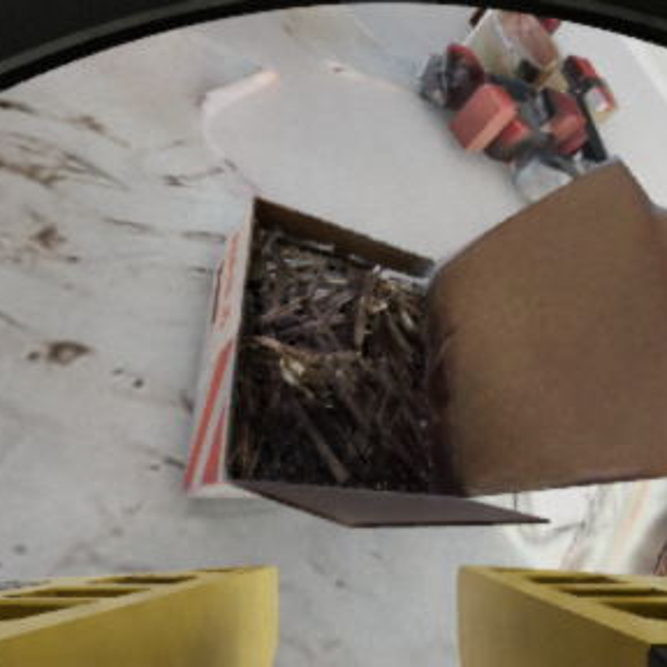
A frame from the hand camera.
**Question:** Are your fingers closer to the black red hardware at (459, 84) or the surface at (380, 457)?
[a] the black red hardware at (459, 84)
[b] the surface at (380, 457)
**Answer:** b

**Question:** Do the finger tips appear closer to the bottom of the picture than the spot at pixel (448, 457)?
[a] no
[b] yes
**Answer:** b

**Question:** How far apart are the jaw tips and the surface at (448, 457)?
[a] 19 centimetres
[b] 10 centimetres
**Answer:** b

